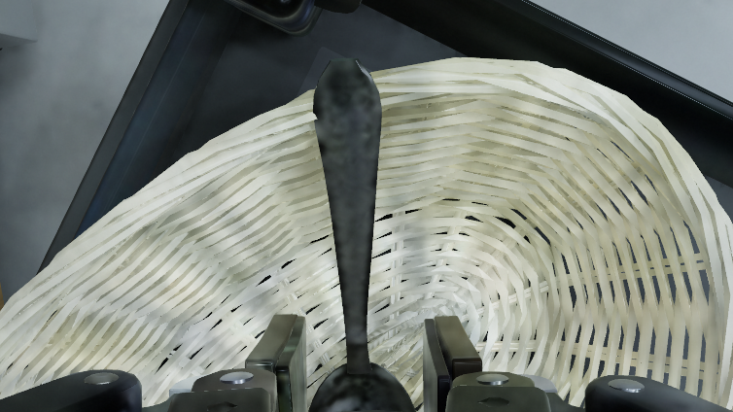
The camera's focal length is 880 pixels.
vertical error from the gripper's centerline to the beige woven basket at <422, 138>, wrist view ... 45 mm up
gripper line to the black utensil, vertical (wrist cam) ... 53 mm up
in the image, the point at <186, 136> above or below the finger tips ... above
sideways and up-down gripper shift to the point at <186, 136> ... 54 mm left, 44 mm up
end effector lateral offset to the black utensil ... 8 mm left
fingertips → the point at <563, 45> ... 111 mm
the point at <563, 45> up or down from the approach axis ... up
